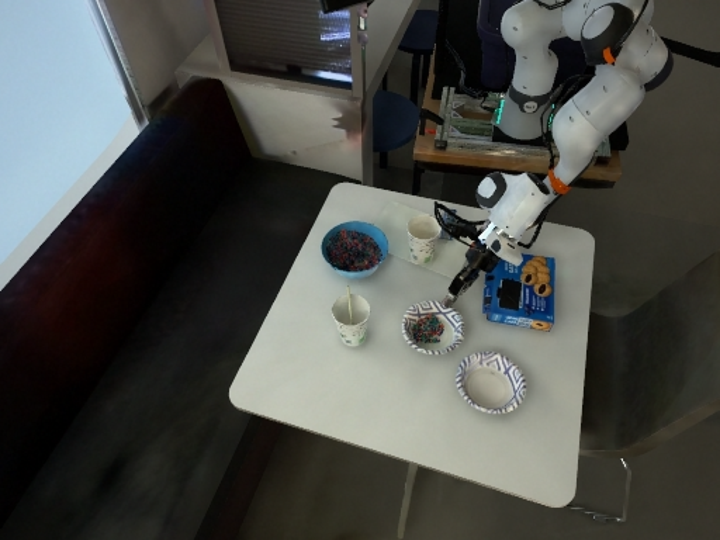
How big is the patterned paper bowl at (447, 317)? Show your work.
Actual span ≈ 14.5 cm
Edges: (402, 327), (463, 327)
Apparent span = 463 - 402 = 61 px
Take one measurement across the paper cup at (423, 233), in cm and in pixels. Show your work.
Actual span ≈ 12.8 cm
Edges: (423, 215), (423, 264)
Apparent span = 264 - 215 = 49 px
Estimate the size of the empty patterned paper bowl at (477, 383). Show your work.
Actual span ≈ 15.2 cm
Edges: (455, 382), (525, 382)
Apparent span = 525 - 455 = 70 px
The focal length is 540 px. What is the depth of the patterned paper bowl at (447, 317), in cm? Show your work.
Depth = focal length × actual span / apparent span = 540 × 14.5 / 61 = 128.4 cm
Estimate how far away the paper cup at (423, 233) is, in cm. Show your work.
Depth = focal length × actual span / apparent span = 540 × 12.8 / 49 = 141.1 cm
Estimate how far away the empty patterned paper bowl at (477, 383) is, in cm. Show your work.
Depth = focal length × actual span / apparent span = 540 × 15.2 / 70 = 117.3 cm
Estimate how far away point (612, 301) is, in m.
2.243
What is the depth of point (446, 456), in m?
1.115
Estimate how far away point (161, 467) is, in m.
1.373
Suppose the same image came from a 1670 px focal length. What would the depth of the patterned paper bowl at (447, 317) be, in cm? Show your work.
Depth = focal length × actual span / apparent span = 1670 × 14.5 / 61 = 397.0 cm
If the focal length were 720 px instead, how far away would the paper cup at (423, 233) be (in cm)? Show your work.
Depth = focal length × actual span / apparent span = 720 × 12.8 / 49 = 188.1 cm
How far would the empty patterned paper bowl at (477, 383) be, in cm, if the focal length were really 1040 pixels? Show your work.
Depth = focal length × actual span / apparent span = 1040 × 15.2 / 70 = 225.8 cm
